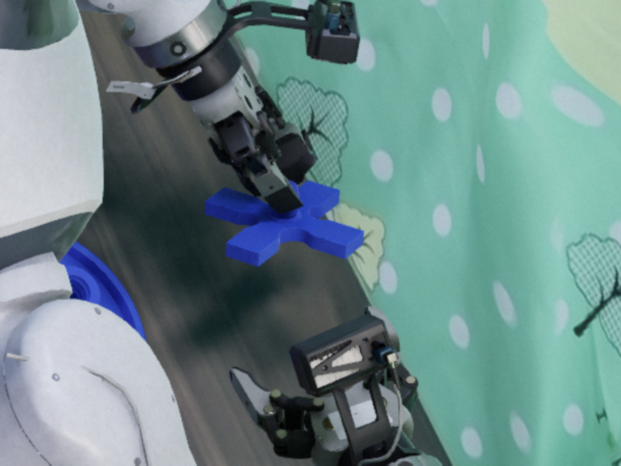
- Is pixel 191,196 at less than 5.7 metres from the camera?
- Yes.
- From where this photo was taken, how far away is pixel 209,456?
- 2.31 metres.
- Camera-to-pixel 267,305 range?
- 2.41 metres.
- Estimate how far from the lens pixel 28,221 is.
- 1.59 metres.
- what depth is pixel 319,223 at
- 2.28 metres.
- what depth is pixel 242,235 at
- 2.25 metres.
- Estimate the distance that separates pixel 209,456 and pixel 319,223.
- 0.21 metres.
- Find the depth of pixel 163,5.
- 2.15 metres.
